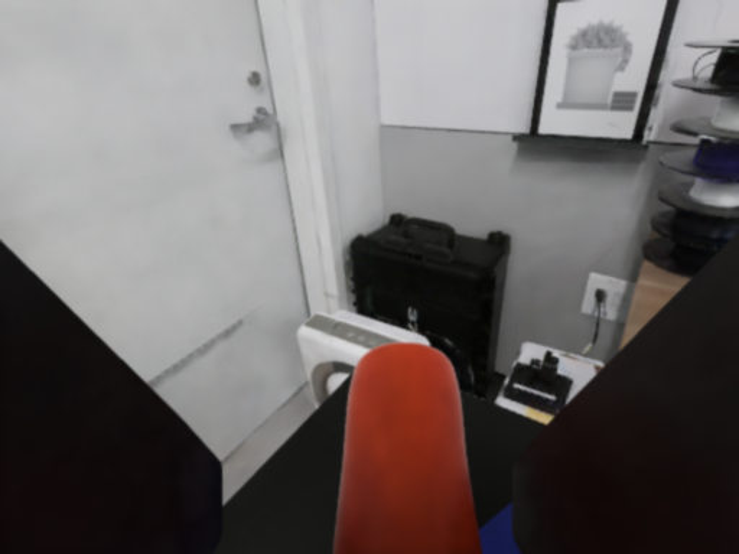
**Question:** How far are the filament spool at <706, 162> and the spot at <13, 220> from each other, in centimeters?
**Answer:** around 128.3 centimeters

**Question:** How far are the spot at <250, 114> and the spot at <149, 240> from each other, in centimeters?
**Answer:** around 43.1 centimeters

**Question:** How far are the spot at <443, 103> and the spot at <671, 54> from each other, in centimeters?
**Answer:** around 55.8 centimeters

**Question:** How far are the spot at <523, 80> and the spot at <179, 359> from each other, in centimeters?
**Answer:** around 119.1 centimeters

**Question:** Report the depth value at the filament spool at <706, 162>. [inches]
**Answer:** around 30.4 inches

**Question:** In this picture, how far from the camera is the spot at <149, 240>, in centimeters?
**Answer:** around 97.9 centimeters

